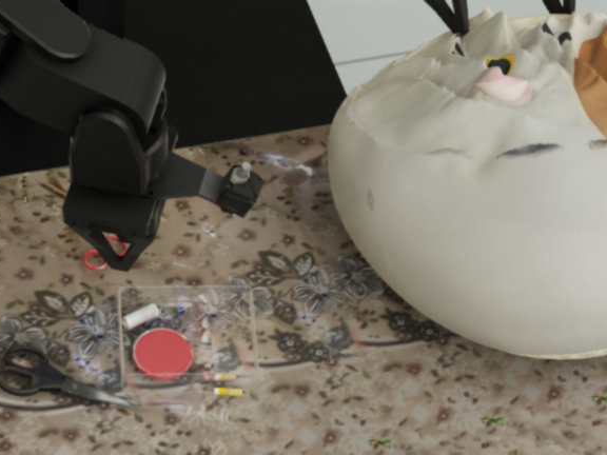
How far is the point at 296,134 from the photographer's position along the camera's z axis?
7.603 feet

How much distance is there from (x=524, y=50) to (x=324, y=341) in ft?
0.908

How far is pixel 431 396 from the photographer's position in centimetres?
215.9

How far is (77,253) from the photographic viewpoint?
221.5 centimetres

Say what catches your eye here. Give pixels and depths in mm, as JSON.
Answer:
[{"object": "white thread spool", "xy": [133, 322], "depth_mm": 2163}, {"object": "red round container", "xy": [160, 344], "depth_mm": 2155}, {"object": "clear plastic container", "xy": [221, 328], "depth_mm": 2179}, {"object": "black handled scissors", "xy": [43, 377], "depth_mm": 2125}]

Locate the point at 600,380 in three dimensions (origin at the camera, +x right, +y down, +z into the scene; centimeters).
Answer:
(23.1, 11.9, 218.4)

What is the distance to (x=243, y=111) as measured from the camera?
293.7 cm

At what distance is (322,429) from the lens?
2129 millimetres

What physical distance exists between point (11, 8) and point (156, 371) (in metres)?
0.327

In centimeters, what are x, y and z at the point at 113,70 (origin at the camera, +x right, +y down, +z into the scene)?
(-13.5, -11.2, 199.3)

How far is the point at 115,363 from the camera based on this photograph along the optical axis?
215.0 cm

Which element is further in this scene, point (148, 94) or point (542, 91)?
point (542, 91)

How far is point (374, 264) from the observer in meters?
2.151

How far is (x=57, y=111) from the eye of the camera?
200.1 centimetres

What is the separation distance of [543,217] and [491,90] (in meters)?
0.118

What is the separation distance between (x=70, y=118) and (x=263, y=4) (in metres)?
1.054

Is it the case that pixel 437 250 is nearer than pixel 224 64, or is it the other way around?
pixel 437 250

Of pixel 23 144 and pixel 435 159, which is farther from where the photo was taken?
pixel 23 144
